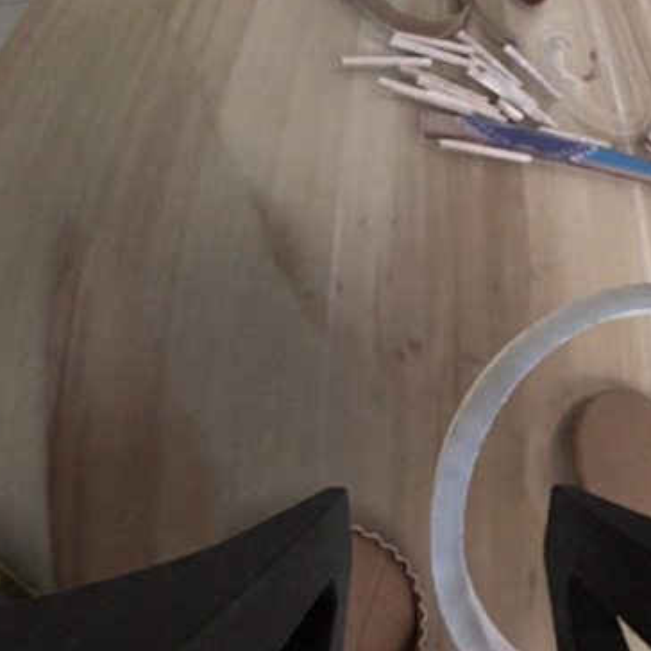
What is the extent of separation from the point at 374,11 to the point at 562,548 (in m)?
0.273

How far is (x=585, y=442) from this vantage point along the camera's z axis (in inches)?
7.24

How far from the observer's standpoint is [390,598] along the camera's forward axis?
169 mm

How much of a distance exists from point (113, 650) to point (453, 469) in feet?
0.213

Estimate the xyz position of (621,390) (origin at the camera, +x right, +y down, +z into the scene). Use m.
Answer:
(0.135, 0.032, 0.201)

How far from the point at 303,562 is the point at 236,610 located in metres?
0.017

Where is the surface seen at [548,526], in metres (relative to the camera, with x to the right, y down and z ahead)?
(0.033, 0.032, 0.068)

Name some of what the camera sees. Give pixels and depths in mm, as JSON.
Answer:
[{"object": "blue strip", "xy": [440, 122], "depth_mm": 226}]

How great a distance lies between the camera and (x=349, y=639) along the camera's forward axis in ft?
0.536

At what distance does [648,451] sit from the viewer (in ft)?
0.617

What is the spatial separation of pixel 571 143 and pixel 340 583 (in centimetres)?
24.9

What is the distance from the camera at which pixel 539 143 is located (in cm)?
22.7

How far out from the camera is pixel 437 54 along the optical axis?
23.6 cm

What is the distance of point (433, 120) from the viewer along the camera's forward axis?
22.6cm

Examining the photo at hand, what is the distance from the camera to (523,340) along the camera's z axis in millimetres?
82
